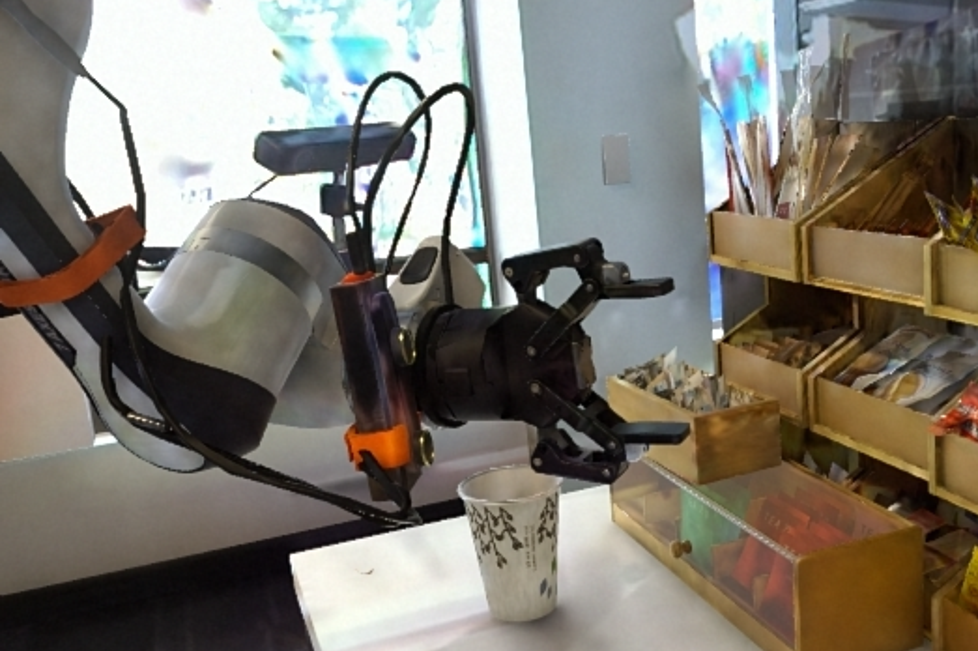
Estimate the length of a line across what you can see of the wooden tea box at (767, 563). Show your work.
Actual span ~ 14.3 cm
Edge pixels: (723, 615), (837, 483)
Span in pixels = sqrt((837 - 723)**2 + (615 - 483)**2) = 174 px
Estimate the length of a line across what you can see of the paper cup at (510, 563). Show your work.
Actual span ~ 13.2 cm
Edge pixels: (510, 466), (510, 620)
Span in pixels = 620 - 466 = 154 px
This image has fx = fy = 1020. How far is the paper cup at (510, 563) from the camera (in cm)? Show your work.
Distance = focal length * actual span / span in pixels = 1020 * 13.2 / 154 = 87.4 cm
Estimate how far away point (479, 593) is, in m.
0.92
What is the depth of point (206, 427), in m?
0.58
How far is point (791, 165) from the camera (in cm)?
90.8
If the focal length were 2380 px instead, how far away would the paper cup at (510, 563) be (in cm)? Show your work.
Distance = focal length * actual span / span in pixels = 2380 * 13.2 / 154 = 204.0 cm
